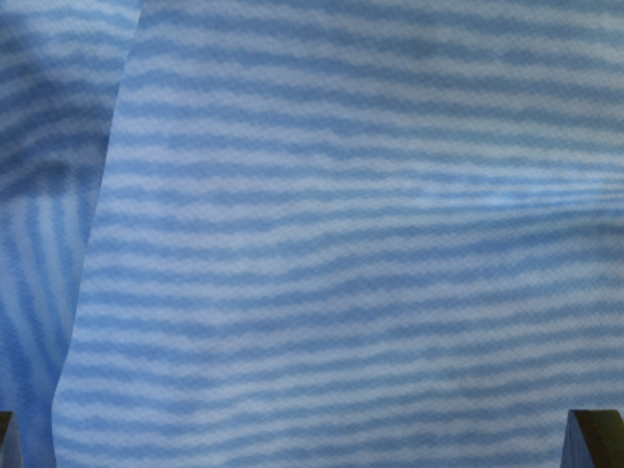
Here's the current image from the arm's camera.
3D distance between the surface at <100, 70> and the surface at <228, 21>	5.8 cm.
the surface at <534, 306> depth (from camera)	26.1 cm.
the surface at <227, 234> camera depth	22.6 cm.
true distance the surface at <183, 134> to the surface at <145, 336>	4.9 cm.
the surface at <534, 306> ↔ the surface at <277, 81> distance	9.3 cm.
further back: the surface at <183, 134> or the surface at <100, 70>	The surface at <100, 70>.
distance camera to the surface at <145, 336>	23.4 cm.
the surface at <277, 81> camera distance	21.3 cm.
